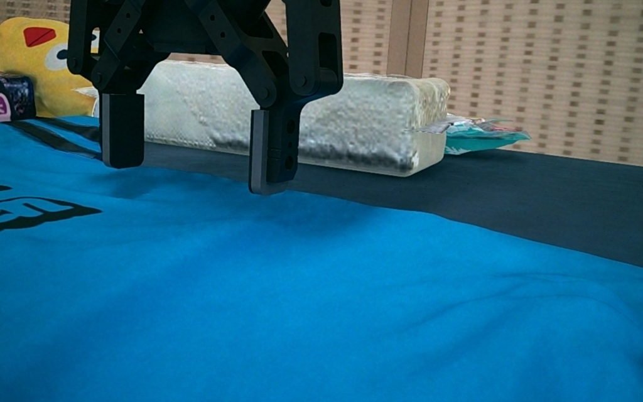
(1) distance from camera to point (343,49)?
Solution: Approx. 1123 mm
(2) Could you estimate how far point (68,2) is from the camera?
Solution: Approx. 1113 mm
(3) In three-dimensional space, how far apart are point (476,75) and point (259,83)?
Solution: Approx. 830 mm
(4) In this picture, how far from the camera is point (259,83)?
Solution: Approx. 281 mm
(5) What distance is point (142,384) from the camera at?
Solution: Approx. 157 mm
